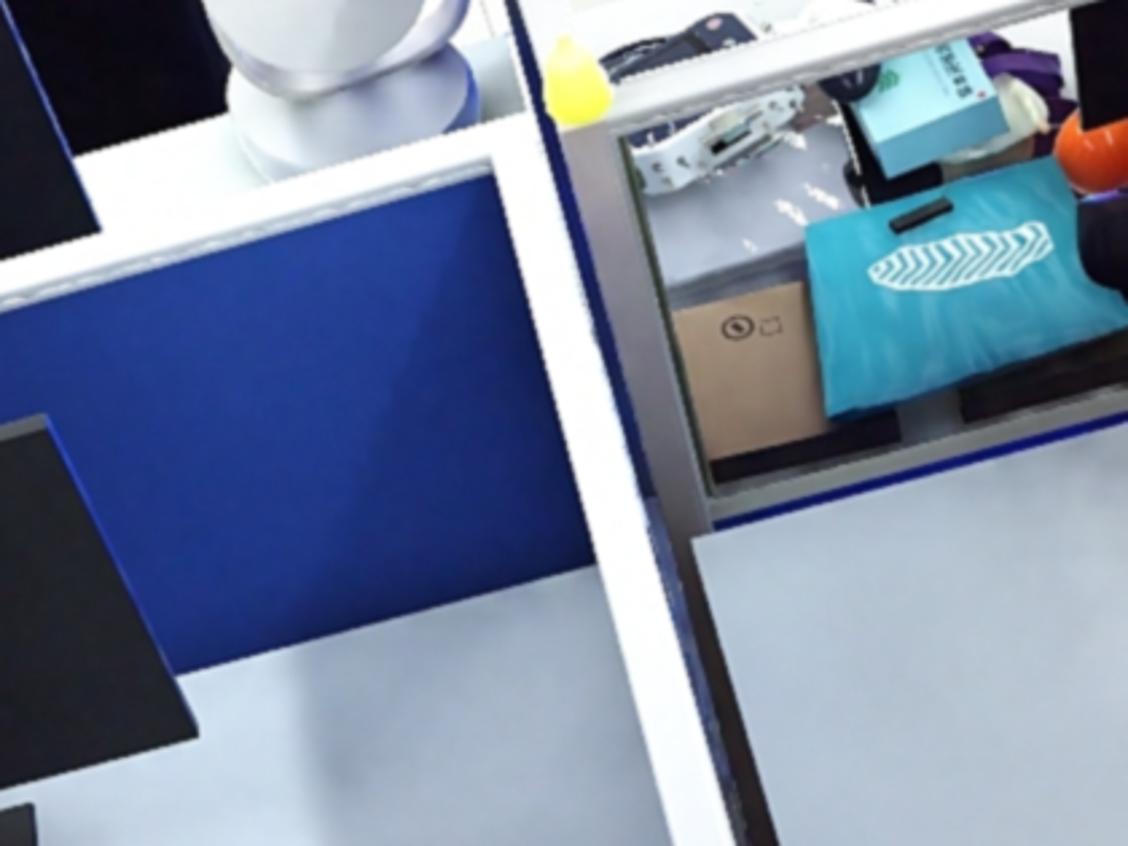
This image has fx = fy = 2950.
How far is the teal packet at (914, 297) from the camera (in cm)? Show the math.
Real span ≈ 20.7 cm
Endpoints: (817, 326), (1076, 250)
Span in the image = sqrt((1076 - 817)^2 + (326 - 250)^2) = 270 px
Distance from the camera = focal length * real span / span in the image = 2950 * 20.7 / 270 = 226.2 cm
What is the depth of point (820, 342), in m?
2.29
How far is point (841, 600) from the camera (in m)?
2.20
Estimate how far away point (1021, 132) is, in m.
2.36
